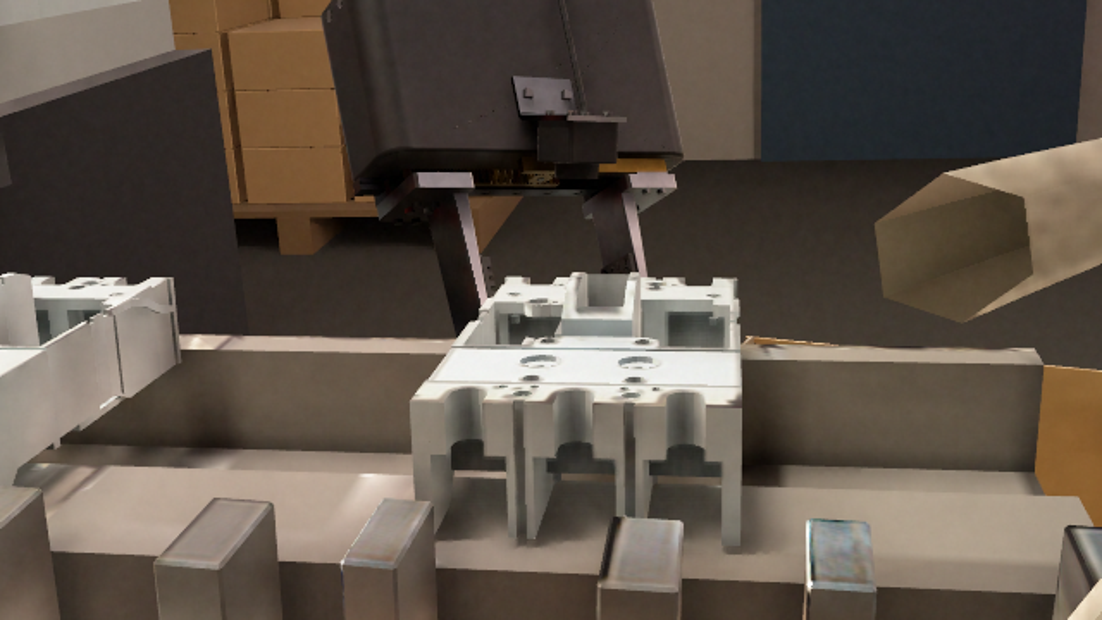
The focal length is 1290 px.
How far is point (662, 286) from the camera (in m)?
0.40
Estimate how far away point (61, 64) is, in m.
1.83
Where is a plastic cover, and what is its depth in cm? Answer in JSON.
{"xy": [601, 391], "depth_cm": 29.8}
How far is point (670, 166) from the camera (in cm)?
56.5
